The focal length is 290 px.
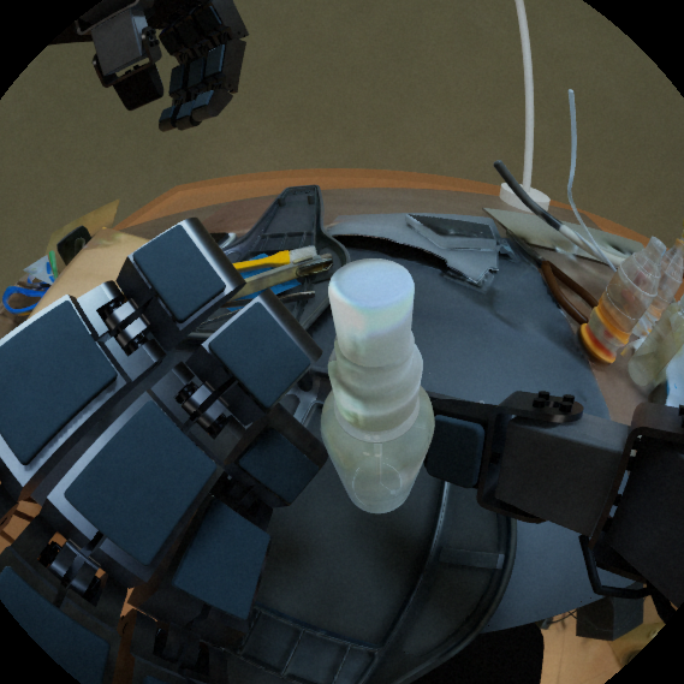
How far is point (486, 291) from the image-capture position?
26.5cm

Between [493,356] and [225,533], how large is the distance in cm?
21.7

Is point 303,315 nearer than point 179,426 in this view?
No

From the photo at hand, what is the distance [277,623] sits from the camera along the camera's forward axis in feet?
0.332

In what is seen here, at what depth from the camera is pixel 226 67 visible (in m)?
0.158

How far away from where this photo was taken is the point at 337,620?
0.103 metres

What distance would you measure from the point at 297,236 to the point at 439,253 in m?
0.175

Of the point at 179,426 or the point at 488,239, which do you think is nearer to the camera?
the point at 179,426

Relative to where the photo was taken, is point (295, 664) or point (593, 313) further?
point (593, 313)

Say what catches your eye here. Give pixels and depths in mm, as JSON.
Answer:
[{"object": "utility knife", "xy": [302, 265], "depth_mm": 276}, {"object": "light grey sheet", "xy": [400, 233], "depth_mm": 319}]

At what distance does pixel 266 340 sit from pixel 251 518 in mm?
60

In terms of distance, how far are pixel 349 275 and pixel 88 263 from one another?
0.939 ft

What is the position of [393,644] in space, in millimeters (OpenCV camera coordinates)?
(26, 153, 89)

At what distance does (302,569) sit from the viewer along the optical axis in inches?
4.91

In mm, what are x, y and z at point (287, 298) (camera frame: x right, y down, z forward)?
(-48, -39, 257)

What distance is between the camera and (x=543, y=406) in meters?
0.065

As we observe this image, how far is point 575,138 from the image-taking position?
12.5 cm

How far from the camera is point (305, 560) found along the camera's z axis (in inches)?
5.03
